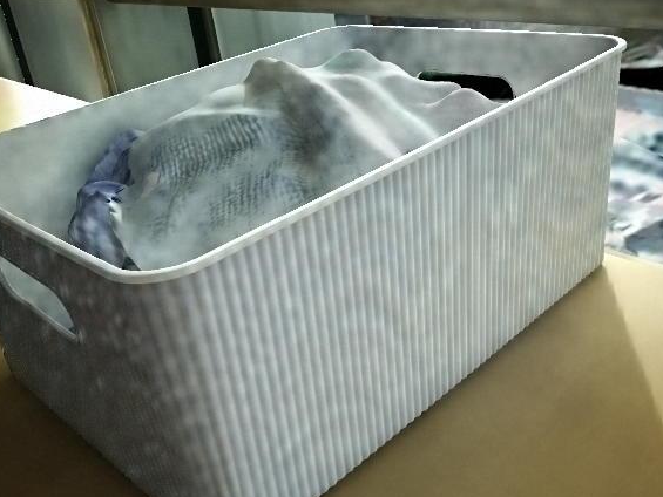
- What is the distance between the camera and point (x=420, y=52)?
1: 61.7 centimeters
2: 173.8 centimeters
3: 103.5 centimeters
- 1
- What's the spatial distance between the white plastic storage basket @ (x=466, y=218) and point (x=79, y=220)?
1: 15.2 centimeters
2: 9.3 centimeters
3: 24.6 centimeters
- 3
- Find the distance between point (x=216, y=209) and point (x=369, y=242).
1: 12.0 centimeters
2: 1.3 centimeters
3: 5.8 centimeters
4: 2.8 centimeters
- 1
